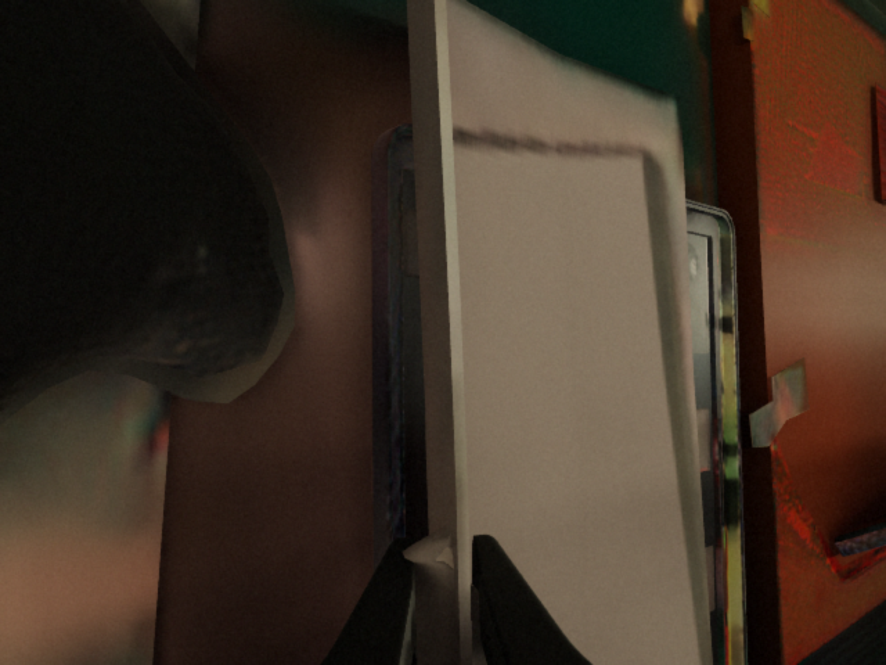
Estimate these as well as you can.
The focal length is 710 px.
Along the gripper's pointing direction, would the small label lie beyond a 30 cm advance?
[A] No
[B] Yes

A

